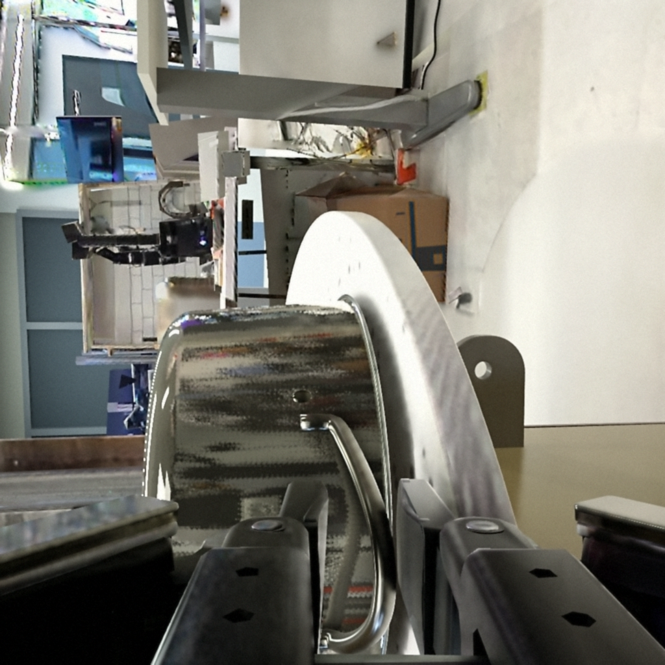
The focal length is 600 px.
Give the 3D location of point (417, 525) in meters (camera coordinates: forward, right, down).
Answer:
(0.100, 0.014, 0.032)

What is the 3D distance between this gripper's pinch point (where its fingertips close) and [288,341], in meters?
0.058

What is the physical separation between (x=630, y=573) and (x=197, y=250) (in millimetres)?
1741

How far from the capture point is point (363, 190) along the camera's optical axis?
1.762 metres

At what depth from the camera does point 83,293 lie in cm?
193.2

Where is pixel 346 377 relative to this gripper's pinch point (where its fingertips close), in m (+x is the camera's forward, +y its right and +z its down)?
(0.030, -0.003, -0.029)

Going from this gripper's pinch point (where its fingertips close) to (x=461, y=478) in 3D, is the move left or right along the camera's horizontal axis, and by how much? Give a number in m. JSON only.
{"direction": "right", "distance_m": 0.021}

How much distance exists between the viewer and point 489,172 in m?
1.367

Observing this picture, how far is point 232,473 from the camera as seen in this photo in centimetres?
14.7

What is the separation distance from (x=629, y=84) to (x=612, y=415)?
0.505 metres

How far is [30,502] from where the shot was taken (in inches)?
16.35

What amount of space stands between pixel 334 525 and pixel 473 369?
0.316 m

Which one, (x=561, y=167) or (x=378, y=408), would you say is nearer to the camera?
(x=378, y=408)

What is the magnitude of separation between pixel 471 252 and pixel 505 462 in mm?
1103

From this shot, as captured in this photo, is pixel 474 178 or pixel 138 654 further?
pixel 474 178

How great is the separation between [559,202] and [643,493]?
2.726 ft

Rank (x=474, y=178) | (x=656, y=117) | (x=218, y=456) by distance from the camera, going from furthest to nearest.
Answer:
(x=474, y=178) > (x=656, y=117) > (x=218, y=456)

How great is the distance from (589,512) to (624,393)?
93.4 centimetres

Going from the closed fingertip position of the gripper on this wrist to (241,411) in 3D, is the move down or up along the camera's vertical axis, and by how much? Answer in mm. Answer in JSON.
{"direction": "up", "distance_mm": 21}

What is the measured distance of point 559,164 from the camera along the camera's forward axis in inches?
42.97

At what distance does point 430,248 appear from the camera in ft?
5.248

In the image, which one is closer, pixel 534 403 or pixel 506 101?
pixel 534 403

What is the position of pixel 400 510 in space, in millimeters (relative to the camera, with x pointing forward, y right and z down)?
(122, 14, 36)

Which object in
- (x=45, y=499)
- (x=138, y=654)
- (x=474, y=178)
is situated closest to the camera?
(x=138, y=654)

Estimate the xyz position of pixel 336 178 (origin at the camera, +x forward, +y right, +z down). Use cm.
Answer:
(171.1, 1.0, -43.6)

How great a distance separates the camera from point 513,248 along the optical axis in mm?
1258

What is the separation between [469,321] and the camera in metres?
1.473
